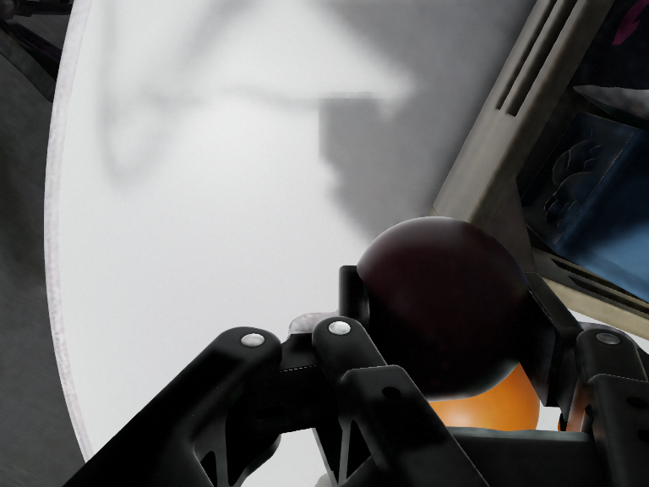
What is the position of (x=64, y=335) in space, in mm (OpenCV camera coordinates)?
(-140, 49, 301)

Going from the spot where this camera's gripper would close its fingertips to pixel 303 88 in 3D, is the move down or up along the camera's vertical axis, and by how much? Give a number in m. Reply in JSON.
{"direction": "up", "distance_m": 0.087}

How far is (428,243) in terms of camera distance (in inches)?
5.77

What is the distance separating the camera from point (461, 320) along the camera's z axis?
0.137 meters

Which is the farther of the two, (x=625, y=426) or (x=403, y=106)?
(x=403, y=106)

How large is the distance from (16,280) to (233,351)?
1555mm

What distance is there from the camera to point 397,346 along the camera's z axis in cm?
14.1

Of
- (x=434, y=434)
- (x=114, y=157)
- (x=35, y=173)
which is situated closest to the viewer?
(x=434, y=434)

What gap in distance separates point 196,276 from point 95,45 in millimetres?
118

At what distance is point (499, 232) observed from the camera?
22.6 cm

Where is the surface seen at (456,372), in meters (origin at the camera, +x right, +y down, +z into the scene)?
(0.033, 0.032, 0.141)

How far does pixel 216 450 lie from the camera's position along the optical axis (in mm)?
98

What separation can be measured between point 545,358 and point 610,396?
43mm

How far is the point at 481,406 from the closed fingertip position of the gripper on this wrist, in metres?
0.094

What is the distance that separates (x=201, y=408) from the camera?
3.73 inches

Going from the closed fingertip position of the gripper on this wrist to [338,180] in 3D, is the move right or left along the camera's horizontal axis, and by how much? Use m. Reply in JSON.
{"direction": "left", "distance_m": 0.026}

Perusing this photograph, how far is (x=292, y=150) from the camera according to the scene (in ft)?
0.872

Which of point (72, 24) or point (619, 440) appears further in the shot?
point (72, 24)

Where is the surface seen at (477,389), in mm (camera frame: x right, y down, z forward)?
(41, 39, 149)

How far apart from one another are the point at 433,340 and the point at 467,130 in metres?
0.153

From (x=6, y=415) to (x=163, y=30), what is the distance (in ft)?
5.602

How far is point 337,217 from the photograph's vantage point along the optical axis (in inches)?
10.95

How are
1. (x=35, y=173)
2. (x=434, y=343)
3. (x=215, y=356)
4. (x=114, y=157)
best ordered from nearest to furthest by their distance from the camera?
(x=215, y=356) < (x=434, y=343) < (x=114, y=157) < (x=35, y=173)

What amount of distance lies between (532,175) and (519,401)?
105mm

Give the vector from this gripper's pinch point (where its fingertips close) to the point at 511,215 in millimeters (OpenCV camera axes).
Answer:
(42, -27, 53)

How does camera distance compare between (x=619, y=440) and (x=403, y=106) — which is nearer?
(x=619, y=440)

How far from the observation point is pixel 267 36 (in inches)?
9.74
